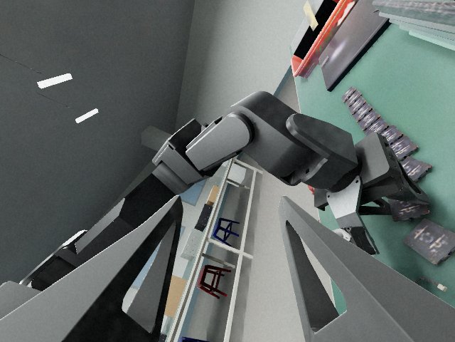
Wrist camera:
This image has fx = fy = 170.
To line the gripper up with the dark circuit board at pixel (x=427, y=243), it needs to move 226 mm right.
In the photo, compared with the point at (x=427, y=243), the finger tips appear higher.
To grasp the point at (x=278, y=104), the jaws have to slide right.
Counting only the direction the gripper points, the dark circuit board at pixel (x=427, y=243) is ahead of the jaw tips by 28 mm.
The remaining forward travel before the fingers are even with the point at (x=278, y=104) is 138 mm.
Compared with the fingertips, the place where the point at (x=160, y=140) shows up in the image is higher.
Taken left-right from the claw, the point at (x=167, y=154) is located 117 mm left.
